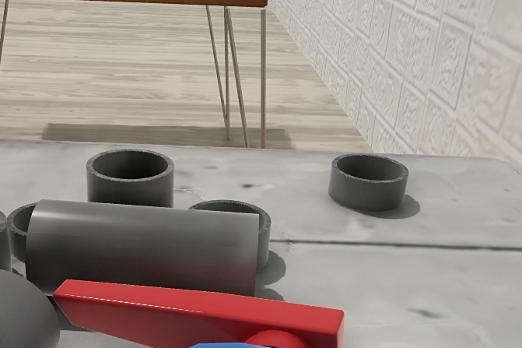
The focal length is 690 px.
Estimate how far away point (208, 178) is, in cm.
26.0
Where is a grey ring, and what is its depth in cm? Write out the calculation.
Position in the image: (359, 189)
Edge pixels: (330, 176), (405, 188)
Apparent span = √((405 - 330)² + (188 - 176)²) = 76 px
Actual span ≈ 2.7 cm
Distance from the camera = focal length · actual span / apparent span = 690 · 2.7 / 76 = 24.5 cm
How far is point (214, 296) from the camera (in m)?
0.147
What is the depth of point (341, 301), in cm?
18.8
